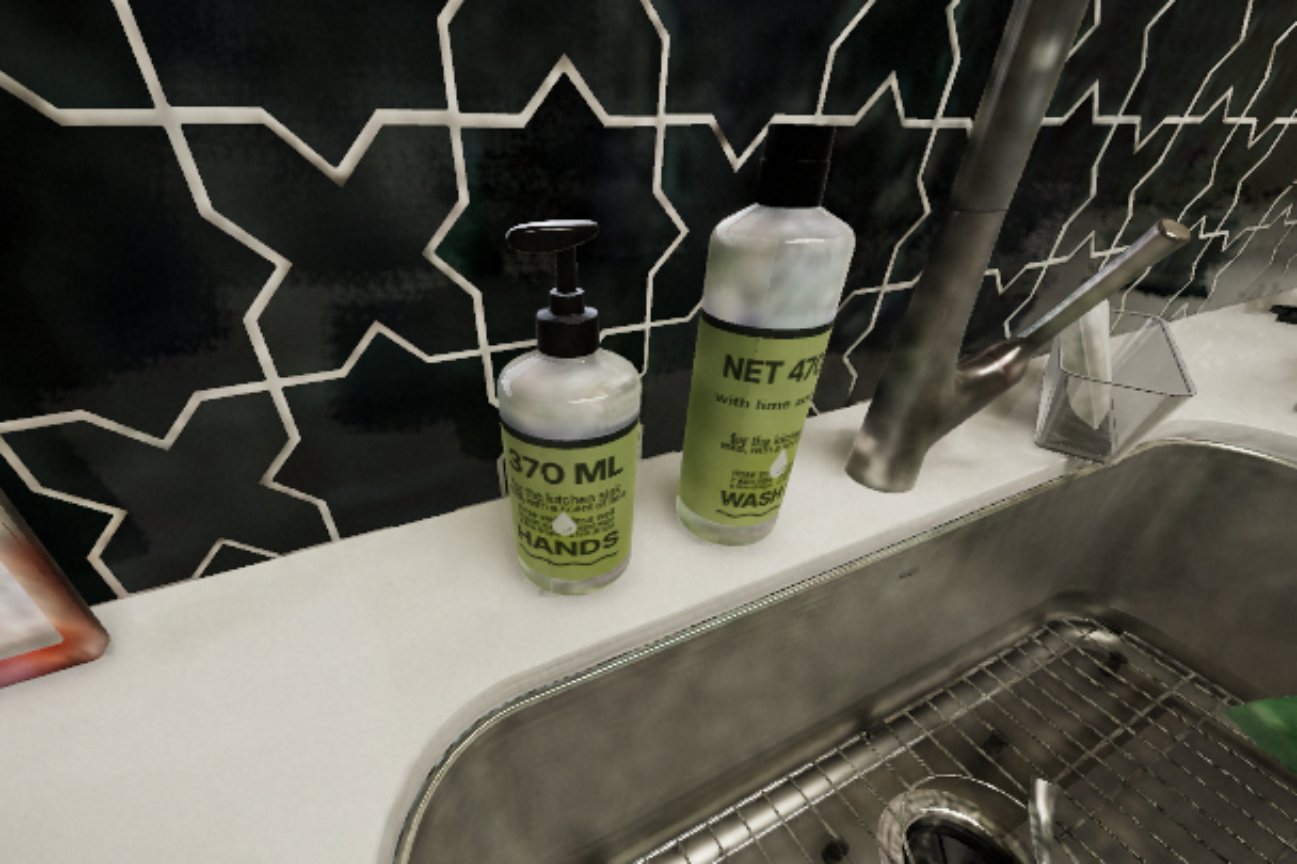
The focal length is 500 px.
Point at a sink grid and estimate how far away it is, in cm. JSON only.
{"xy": [999, 741], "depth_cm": 42.5}
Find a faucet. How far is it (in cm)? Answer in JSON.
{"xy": [958, 263], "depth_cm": 27.3}
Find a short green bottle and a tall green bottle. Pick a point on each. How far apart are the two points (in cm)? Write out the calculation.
Short green bottle: at (551, 438), depth ≈ 21.1 cm
Tall green bottle: at (773, 269), depth ≈ 20.9 cm
Offset in the image plane ≈ 11.7 cm
Depth offset = 21.1 − 20.9 = 0.2 cm
Total distance = √(offset in the image plane² + depth offset²) = √(11.7² + 0.2²) = 11.7 cm
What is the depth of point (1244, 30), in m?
0.407
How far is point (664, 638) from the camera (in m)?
0.274
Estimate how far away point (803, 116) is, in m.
0.288
